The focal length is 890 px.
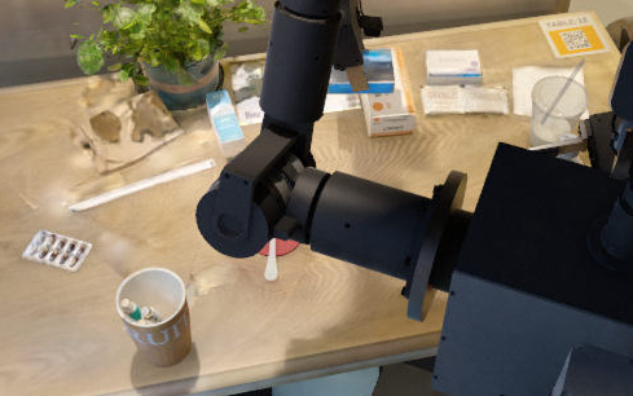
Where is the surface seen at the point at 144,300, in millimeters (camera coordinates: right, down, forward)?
(-234, 140, 1227)

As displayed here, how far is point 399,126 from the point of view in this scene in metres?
1.470

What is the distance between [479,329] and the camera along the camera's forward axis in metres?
0.887

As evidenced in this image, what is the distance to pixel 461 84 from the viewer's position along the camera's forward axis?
5.112 feet

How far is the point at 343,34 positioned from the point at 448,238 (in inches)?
16.93

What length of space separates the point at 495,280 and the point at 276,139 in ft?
0.989

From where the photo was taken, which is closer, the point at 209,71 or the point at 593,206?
the point at 593,206

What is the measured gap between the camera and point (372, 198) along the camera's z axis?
941 mm

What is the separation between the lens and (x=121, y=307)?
1167 millimetres

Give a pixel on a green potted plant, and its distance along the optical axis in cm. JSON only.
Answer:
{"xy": [170, 36], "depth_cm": 141.7}

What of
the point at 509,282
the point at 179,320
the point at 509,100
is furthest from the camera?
the point at 509,100

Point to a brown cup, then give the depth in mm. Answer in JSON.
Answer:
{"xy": [168, 333], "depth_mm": 1161}

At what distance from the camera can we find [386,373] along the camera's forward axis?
1.648 m

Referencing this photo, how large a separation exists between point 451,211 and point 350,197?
109 mm

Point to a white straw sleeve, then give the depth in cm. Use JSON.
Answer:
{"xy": [174, 171], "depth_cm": 144.6}

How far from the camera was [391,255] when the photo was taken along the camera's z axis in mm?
929

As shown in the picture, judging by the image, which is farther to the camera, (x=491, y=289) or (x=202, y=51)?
(x=202, y=51)

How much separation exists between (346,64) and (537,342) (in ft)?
1.836

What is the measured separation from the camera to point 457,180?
916 millimetres

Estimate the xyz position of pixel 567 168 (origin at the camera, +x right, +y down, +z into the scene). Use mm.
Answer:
(256, -30, 900)

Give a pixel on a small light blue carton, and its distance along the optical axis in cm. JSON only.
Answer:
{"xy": [232, 127], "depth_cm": 145.1}
